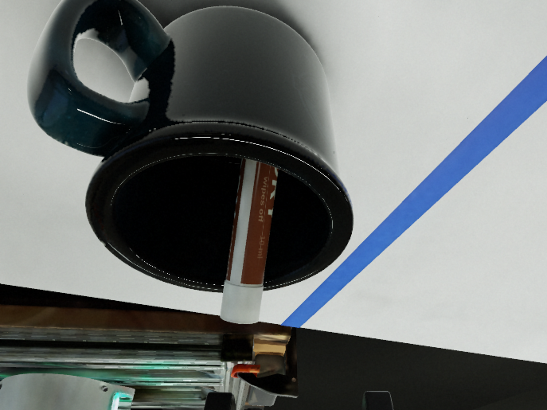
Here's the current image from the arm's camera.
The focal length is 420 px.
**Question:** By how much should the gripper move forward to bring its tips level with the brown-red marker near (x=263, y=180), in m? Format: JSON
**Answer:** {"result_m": 0.092}

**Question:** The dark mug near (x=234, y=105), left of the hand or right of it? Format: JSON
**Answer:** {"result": "left"}

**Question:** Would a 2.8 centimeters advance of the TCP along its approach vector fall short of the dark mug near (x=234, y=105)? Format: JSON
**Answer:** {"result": true}

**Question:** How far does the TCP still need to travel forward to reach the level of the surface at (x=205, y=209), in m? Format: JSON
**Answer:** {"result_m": 0.119}

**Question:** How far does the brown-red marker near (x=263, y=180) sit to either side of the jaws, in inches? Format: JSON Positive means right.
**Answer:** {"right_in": -0.7}

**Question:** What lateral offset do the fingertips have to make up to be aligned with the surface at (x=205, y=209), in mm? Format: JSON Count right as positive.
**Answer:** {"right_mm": -51}

